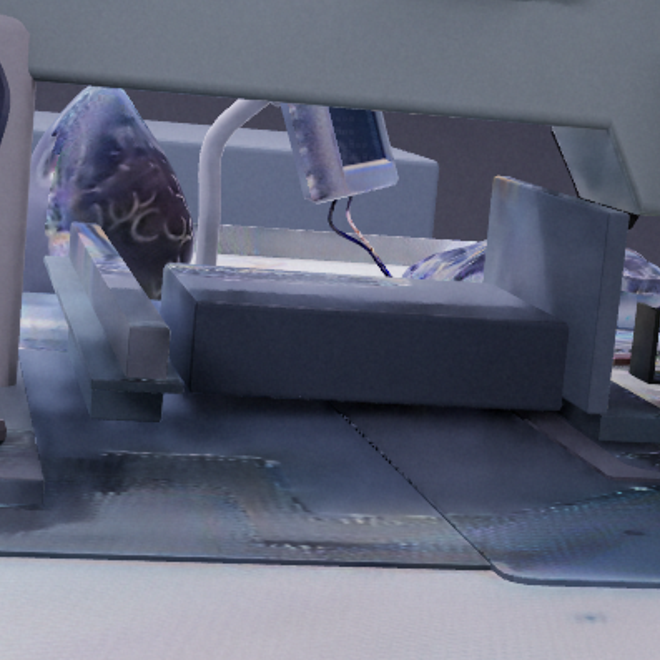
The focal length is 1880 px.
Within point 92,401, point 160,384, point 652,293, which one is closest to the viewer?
point 160,384

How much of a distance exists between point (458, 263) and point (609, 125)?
486 mm

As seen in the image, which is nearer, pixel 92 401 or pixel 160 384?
pixel 160 384

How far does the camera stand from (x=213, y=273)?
107.6 centimetres

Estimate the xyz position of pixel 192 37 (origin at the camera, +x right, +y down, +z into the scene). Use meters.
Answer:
(-0.068, -0.145, 0.937)

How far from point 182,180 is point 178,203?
1.214 metres

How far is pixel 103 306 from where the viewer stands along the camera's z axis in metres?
1.013

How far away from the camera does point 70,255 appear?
1281 mm

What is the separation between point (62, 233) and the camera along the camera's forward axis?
1401mm

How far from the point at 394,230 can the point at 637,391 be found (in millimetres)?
1607

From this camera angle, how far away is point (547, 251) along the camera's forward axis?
3.446 feet

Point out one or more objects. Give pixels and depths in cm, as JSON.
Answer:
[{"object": "grey rail", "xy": [112, 353], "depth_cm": 94.0}, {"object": "monitor", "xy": [326, 140], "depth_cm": 142.0}]

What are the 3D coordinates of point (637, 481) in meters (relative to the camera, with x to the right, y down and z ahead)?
(0.148, 0.073, 0.902)

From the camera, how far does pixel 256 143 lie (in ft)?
8.926

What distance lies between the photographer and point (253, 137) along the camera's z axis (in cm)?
288.5

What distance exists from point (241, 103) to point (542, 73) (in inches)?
22.27

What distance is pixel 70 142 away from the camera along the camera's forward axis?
141.4 cm

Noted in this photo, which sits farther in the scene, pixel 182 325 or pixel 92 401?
pixel 182 325
